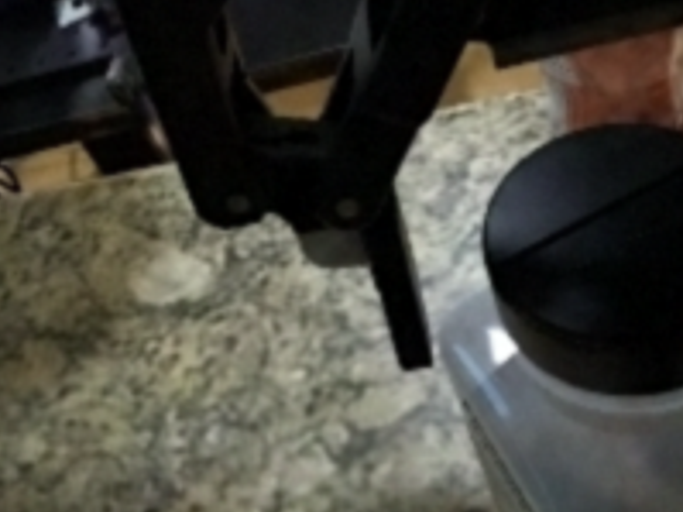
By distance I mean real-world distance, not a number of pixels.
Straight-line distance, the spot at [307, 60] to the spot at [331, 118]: 515 millimeters.
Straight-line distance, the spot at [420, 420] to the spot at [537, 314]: 200 millimeters.
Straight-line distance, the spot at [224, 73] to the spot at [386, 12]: 33 millimeters.
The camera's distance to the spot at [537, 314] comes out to 188 millimeters.
